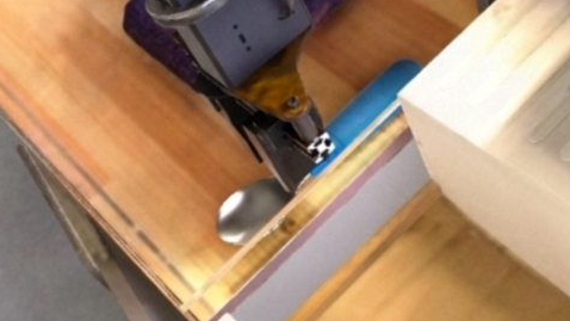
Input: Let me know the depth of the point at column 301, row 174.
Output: around 403 millimeters
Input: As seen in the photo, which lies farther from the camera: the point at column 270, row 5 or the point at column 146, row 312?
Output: the point at column 146, row 312
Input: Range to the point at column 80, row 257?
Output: around 468 millimeters
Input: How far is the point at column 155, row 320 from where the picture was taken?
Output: around 454 millimeters
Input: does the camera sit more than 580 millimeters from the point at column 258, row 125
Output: no
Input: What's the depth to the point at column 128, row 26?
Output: around 515 millimeters
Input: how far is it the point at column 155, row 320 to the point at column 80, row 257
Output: around 54 millimeters
